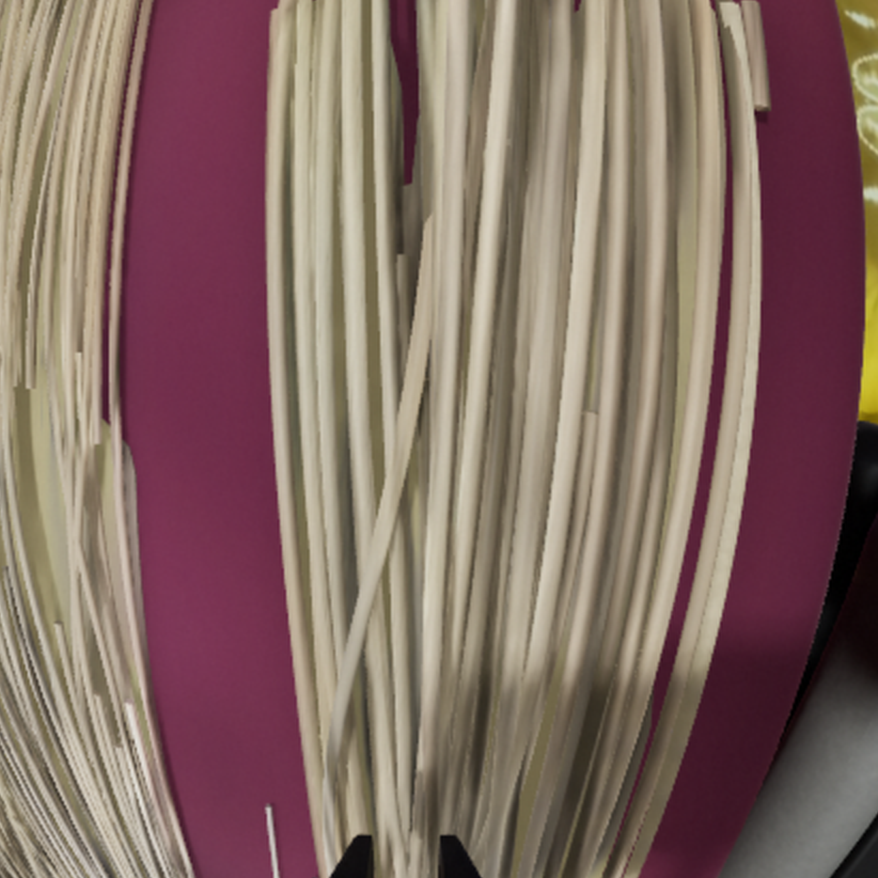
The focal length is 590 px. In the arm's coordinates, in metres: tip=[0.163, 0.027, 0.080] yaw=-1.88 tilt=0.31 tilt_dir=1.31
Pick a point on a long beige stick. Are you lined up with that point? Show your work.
Long beige stick: at (723, 569)
Where the gripper would land: (432, 794)
Gap right in the picture ~ 0.052 m
Gap up in the picture ~ 0.057 m
Picture right, in the arm's axes = (cos(yaw), sin(yaw)) = (cos(-1.88), sin(-1.88)) = (-0.304, -0.953)
Picture up, in the arm's axes = (-sin(yaw), cos(yaw)) = (0.953, -0.304)
Move = gap right * picture right + gap up * picture up = 0.052 * (-0.304, -0.953) + 0.057 * (0.953, -0.304) = (0.039, -0.067) m
New position = tip + move = (0.163, 0.027) + (0.039, -0.067) = (0.202, -0.040) m
Distance to move = sqrt(0.039**2 + (-0.067)**2) = 0.078 m
Lined up (within 0.02 m)? 0.078 >= 0.02, so no
